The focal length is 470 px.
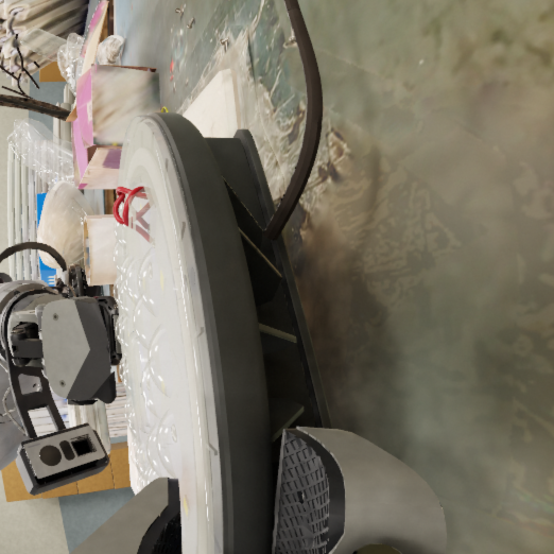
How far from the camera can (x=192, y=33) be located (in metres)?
0.344

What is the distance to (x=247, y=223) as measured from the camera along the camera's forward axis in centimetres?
14.0

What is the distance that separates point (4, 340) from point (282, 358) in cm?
28.5

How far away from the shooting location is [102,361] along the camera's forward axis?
0.795 ft

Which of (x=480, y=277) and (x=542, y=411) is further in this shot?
(x=480, y=277)

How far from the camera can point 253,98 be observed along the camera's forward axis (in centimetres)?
25.5

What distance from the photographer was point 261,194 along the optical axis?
17.0 cm

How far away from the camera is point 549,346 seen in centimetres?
11.1

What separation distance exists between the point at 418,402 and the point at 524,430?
4.5 cm

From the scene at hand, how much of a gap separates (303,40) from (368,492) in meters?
0.127

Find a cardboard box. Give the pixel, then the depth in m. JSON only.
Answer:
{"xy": [106, 123], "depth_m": 0.405}

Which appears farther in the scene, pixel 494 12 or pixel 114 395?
pixel 114 395

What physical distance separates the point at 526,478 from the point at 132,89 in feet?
1.439

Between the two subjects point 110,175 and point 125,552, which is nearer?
point 125,552

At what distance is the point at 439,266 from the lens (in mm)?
148

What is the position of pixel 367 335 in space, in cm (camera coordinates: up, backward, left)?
(-2.2, -18.2, -3.6)

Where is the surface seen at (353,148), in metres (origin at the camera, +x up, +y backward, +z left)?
(0.051, -0.184, -0.031)

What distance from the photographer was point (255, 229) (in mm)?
143
